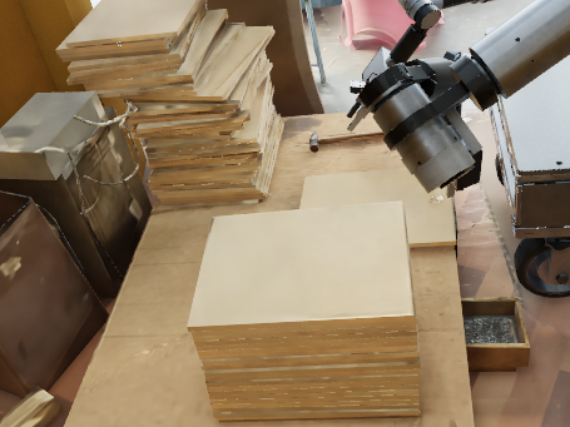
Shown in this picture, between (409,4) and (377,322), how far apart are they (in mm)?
800

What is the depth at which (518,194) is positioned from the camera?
1.092 m

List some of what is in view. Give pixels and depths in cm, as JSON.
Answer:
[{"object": "brown bin", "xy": [20, 329], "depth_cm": 128.1}, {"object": "board", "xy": [179, 49], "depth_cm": 138.9}]

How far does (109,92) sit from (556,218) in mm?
908

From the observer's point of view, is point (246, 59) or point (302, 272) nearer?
point (302, 272)

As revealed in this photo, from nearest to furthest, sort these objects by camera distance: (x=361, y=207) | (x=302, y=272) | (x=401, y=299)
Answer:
(x=401, y=299) < (x=302, y=272) < (x=361, y=207)

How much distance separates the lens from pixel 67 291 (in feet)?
4.512

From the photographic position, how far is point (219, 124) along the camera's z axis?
1.424 meters

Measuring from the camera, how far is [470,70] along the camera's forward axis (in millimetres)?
698

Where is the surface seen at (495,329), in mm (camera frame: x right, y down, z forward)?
(385, 214, 1265)

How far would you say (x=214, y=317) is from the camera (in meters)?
0.975

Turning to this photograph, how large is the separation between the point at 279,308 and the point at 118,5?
899 millimetres

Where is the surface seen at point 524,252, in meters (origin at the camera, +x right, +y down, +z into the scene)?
(0.439, 0.072, 1.272)

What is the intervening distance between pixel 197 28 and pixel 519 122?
75.8 centimetres

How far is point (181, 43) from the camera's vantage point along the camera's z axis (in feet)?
4.632

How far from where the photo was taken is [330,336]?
959 mm

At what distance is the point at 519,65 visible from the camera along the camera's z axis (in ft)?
2.249

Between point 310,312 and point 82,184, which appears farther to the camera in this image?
point 82,184
